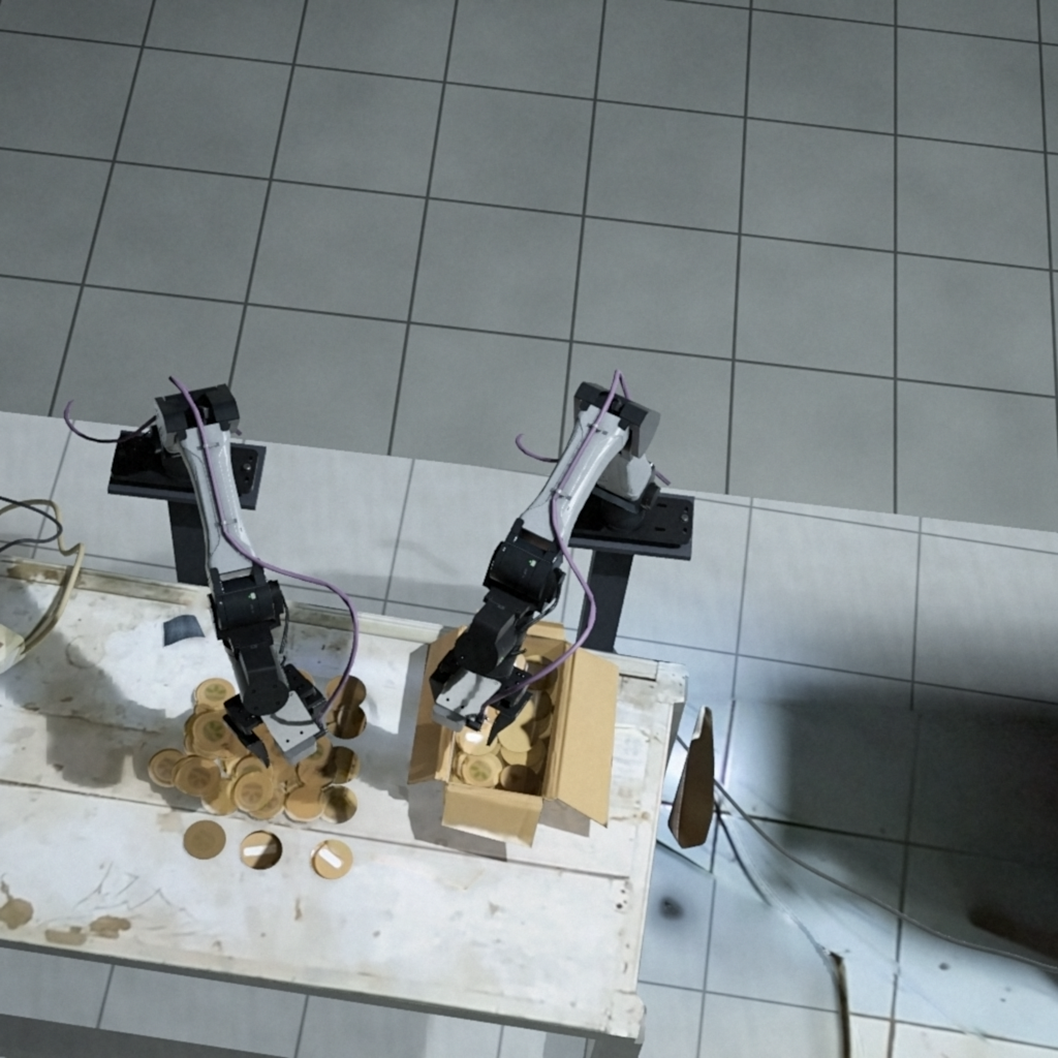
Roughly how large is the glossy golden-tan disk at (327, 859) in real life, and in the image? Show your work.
Actual span: about 5.5 cm
Edges: (309, 859), (353, 859)
Span in pixels = 353 - 309 = 44 px
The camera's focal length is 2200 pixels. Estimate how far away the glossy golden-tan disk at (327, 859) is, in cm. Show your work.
Distance from the camera = focal length * actual span / span in pixels = 2200 * 5.5 / 44 = 275.0 cm
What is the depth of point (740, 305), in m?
4.114
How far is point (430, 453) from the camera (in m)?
3.889
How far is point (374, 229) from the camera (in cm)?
414.6
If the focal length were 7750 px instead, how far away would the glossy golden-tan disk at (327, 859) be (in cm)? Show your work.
Distance from the camera = focal length * actual span / span in pixels = 7750 * 5.5 / 44 = 968.8 cm
